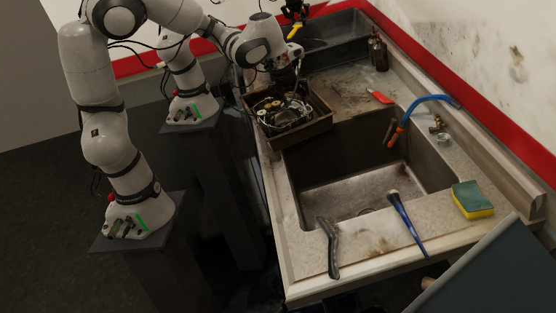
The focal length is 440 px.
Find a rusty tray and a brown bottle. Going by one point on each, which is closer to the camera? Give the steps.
Rusty tray: at (320, 124), depth ≈ 162.0 cm
Brown bottle: at (383, 54), depth ≈ 188.0 cm
Compare the depths: 162.0 < 188.0
Closer: rusty tray
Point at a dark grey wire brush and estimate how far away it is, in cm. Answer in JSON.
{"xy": [321, 220], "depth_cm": 126.2}
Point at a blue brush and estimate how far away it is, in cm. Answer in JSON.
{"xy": [396, 204], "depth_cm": 124.1}
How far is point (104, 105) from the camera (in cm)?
116.4
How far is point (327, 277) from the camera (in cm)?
110.7
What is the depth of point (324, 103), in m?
1.675
